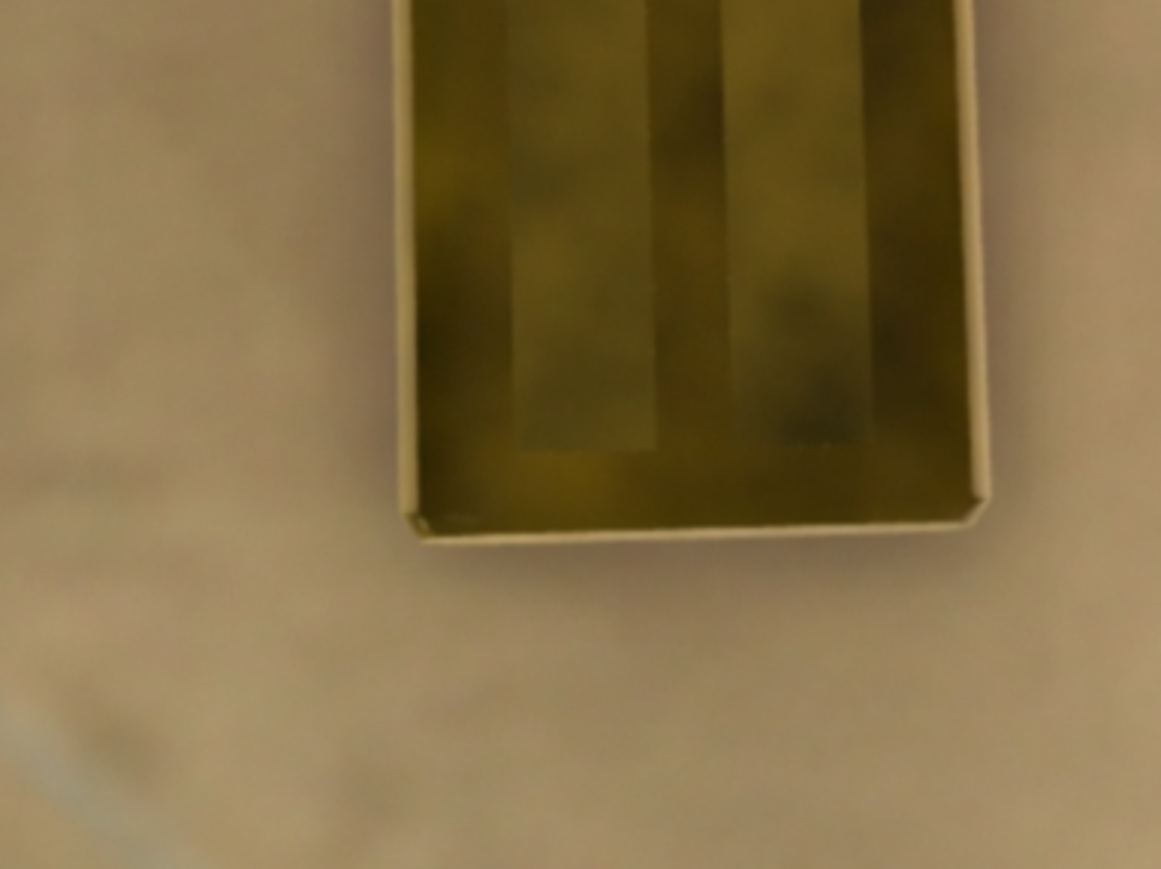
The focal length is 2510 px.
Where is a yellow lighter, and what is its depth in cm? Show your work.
Position in the image: (580, 315)
Endpoints: (395, 87), (973, 79)
Apparent size = sqrt((973 - 395)**2 + (87 - 79)**2) = 578 px
True size ~ 2.3 cm
Depth = focal length * true size / apparent size = 2510 * 2.3 / 578 = 10.0 cm
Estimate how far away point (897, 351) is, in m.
0.10
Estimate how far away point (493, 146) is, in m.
0.10
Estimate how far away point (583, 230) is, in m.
0.10
